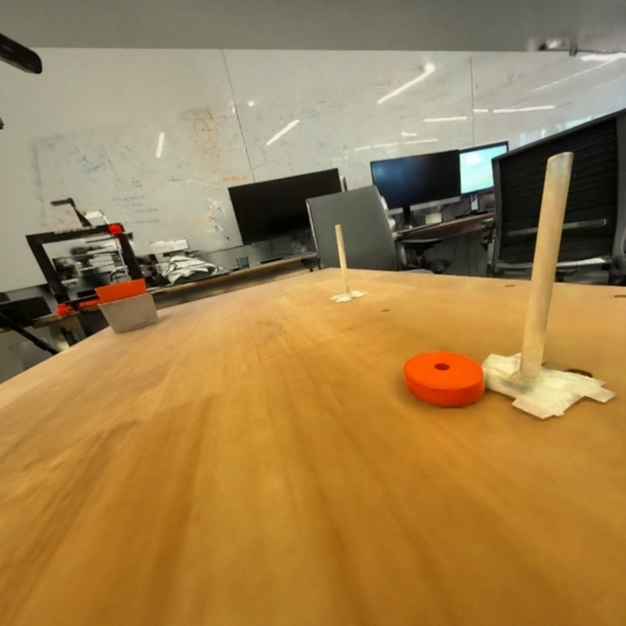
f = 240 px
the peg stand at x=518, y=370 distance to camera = 4.6 inches
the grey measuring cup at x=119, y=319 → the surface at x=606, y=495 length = 22.4 inches
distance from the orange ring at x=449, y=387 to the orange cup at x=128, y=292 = 20.5 inches
